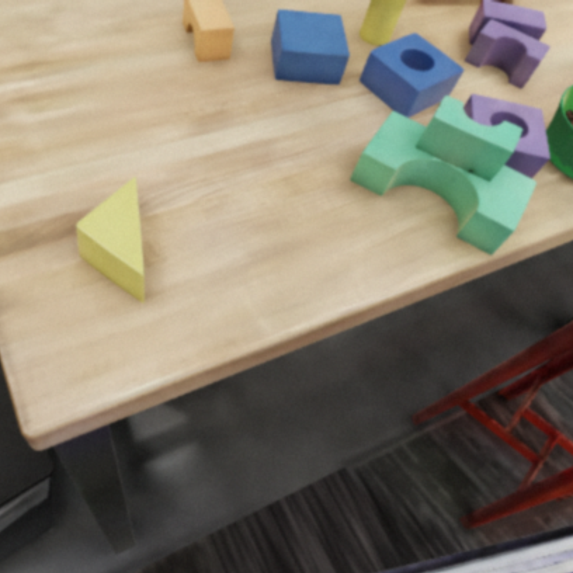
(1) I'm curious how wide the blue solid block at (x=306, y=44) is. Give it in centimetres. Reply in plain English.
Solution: Around 8.9 cm, I'd say.
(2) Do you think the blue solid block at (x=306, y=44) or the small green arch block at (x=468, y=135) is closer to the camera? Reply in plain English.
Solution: The closer one is the small green arch block.
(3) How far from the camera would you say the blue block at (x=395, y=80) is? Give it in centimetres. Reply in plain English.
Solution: Approximately 57.3 cm.
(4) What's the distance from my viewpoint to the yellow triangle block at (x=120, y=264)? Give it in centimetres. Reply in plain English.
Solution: The depth is 41.9 cm.
